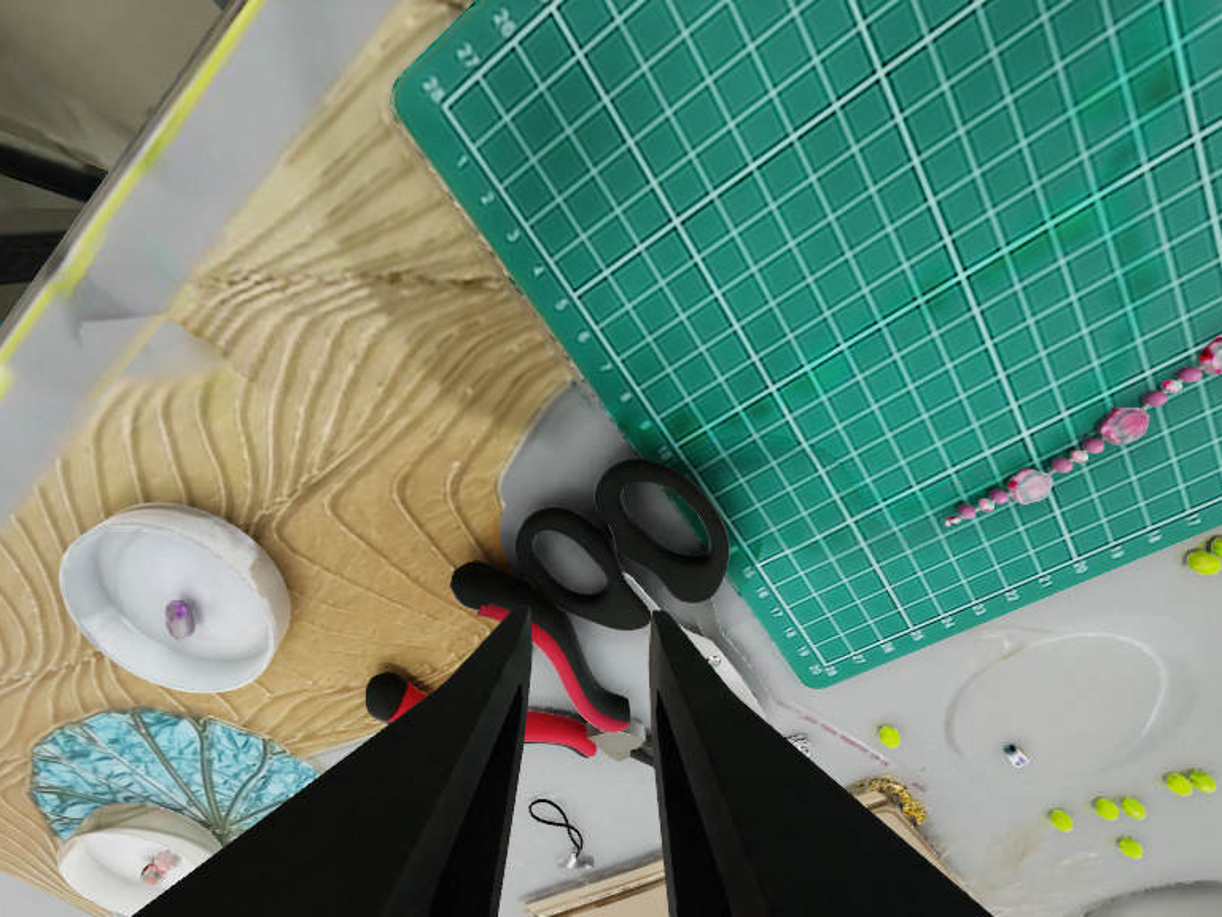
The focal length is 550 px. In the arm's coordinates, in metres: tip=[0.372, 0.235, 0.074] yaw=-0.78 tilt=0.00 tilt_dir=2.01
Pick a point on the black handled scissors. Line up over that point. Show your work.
Black handled scissors: pixel (681, 578)
Spot straight below the gripper: (595, 493)
Error right in the image: about 0.027 m
Error up in the image: about -0.023 m
Image right, in the arm's axes = (cos(yaw), sin(yaw)) = (cos(-0.78), sin(-0.78)) = (0.711, -0.703)
Image up, in the arm's axes = (-sin(yaw), cos(yaw)) = (0.703, 0.711)
Move = error right * image right + error up * image up = 0.027 * (0.711, -0.703) + (-0.023) * (0.703, 0.711) = (0.003, -0.035) m
Target = tip + move = (0.372, 0.235) + (0.003, -0.035) = (0.375, 0.200) m
Length of the move = sqrt(0.003^2 + (-0.035)^2) = 0.035 m
Lined up to begin with (within 0.02 m)? 0.035 >= 0.02, so no
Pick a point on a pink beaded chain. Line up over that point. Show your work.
Pink beaded chain: pixel (1218, 352)
Spot straight below the gripper: (595, 493)
Error right in the image: about 0.152 m
Error up in the image: about 0.047 m
Image right, in the arm's axes = (cos(yaw), sin(yaw)) = (cos(-0.78), sin(-0.78)) = (0.711, -0.703)
Image up, in the arm's axes = (-sin(yaw), cos(yaw)) = (0.703, 0.711)
Move = error right * image right + error up * image up = 0.152 * (0.711, -0.703) + 0.047 * (0.703, 0.711) = (0.141, -0.073) m
Target = tip + move = (0.372, 0.235) + (0.141, -0.073) = (0.513, 0.162) m
Length of the move = sqrt(0.141^2 + (-0.073)^2) = 0.159 m
Lined up to begin with (within 0.02 m)? 0.159 >= 0.02, so no
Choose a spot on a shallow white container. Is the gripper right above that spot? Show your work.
Shallow white container: pixel (115, 575)
Spot straight below the gripper: (595, 493)
Error right in the image: about -0.162 m
Error up in the image: about -0.035 m
Image right, in the arm's axes = (cos(yaw), sin(yaw)) = (cos(-0.78), sin(-0.78)) = (0.711, -0.703)
Image up, in the arm's axes = (-sin(yaw), cos(yaw)) = (0.703, 0.711)
Move = error right * image right + error up * image up = -0.162 * (0.711, -0.703) + (-0.035) * (0.703, 0.711) = (-0.140, 0.089) m
Target = tip + move = (0.372, 0.235) + (-0.140, 0.089) = (0.232, 0.324) m
Length of the move = sqrt((-0.140)^2 + 0.089^2) = 0.166 m
Lined up (within 0.02 m)? 0.166 >= 0.02, so no
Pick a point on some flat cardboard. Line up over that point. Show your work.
Flat cardboard: pixel (557, 903)
Spot straight below the gripper: (595, 493)
Error right in the image: about -0.014 m
Error up in the image: about -0.222 m
Image right, in the arm's axes = (cos(yaw), sin(yaw)) = (cos(-0.78), sin(-0.78)) = (0.711, -0.703)
Image up, in the arm's axes = (-sin(yaw), cos(yaw)) = (0.703, 0.711)
Move = error right * image right + error up * image up = -0.014 * (0.711, -0.703) + (-0.222) * (0.703, 0.711) = (-0.166, -0.148) m
Target = tip + move = (0.372, 0.235) + (-0.166, -0.148) = (0.206, 0.087) m
Length of the move = sqrt((-0.166)^2 + (-0.148)^2) = 0.222 m
Lined up to begin with (within 0.02 m)? 0.222 >= 0.02, so no
